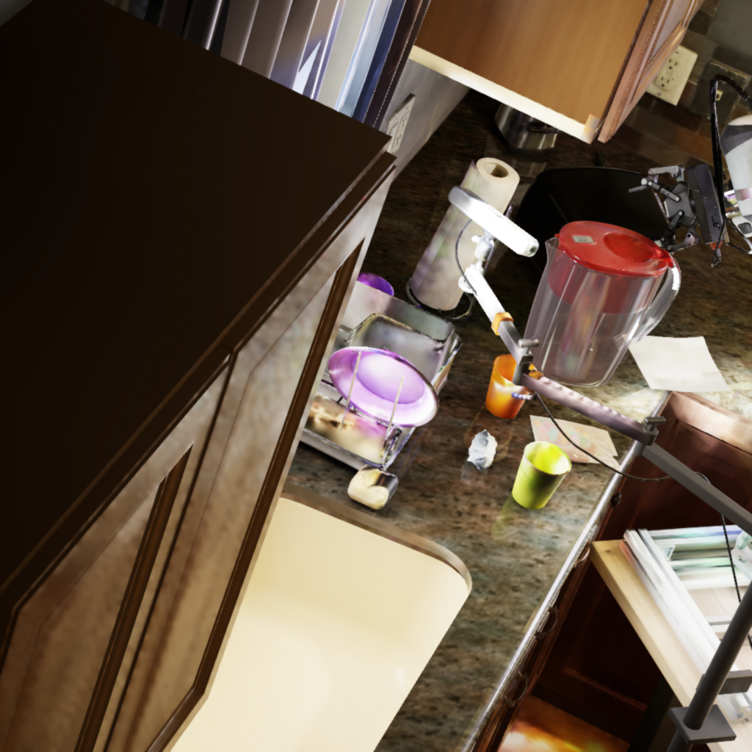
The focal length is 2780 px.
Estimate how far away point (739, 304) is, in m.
5.13
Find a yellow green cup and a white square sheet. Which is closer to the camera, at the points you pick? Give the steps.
Yellow green cup: at (536, 492), depth: about 442.5 cm
White square sheet: at (651, 355), depth: about 490.6 cm
Comparison: 442.5 < 490.6
Answer: yellow green cup
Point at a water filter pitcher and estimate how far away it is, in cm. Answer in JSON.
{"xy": [565, 304], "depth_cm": 464.5}
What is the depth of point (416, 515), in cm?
435.6
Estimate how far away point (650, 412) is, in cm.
477.0
